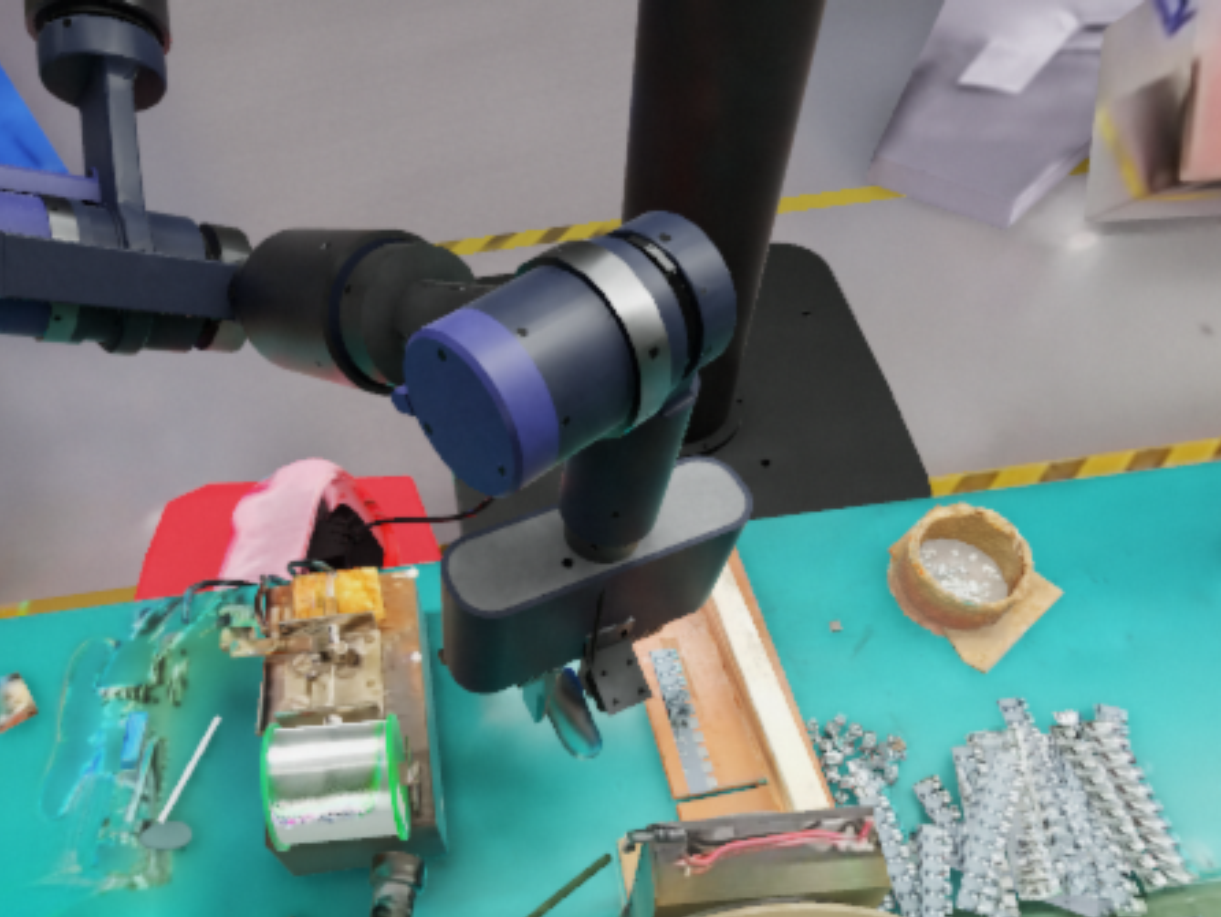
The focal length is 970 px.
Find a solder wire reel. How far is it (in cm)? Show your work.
Pixel: (357, 767)
Endpoints: (263, 788), (399, 776)
Apparent size = √((399 - 263)² + (788 - 776)²) = 137 px
Actual size ≈ 7.1 cm
Depth = focal length × actual size / apparent size = 970 × 7.1 / 137 = 50.3 cm
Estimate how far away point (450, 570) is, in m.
0.450
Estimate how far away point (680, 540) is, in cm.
46.7
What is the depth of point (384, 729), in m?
0.524
